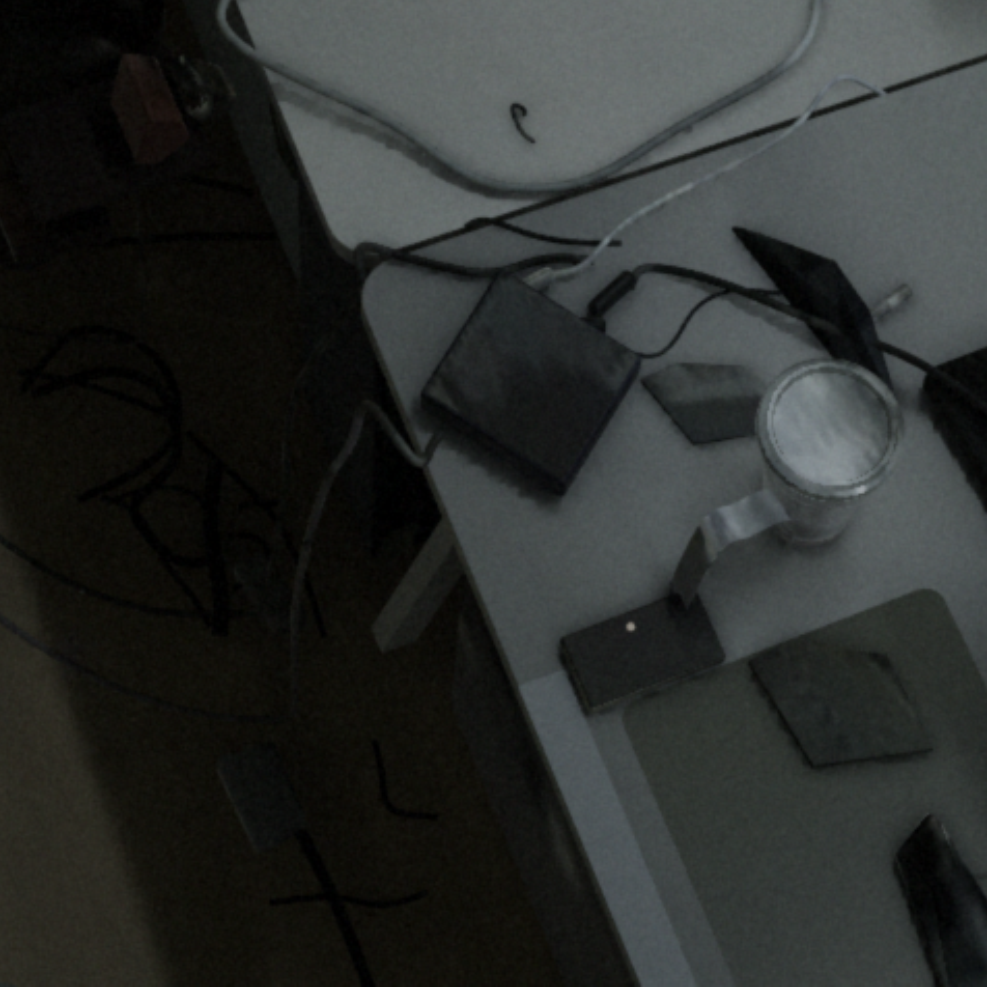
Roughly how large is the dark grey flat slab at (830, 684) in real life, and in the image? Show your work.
Physical size ~ 9.5 cm
Endpoints: (807, 639), (868, 760)
Size in the image = sqrt((868 - 807)**2 + (760 - 639)**2) = 136 px
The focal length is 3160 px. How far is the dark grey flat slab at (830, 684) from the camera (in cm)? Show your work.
Depth = focal length * physical size / size in the image = 3160 * 9.5 / 136 = 220.7 cm
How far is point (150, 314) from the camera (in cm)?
308.7
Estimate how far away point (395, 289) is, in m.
2.313
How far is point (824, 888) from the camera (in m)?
2.146
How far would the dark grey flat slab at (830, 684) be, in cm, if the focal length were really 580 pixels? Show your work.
Depth = focal length * physical size / size in the image = 580 * 9.5 / 136 = 40.5 cm
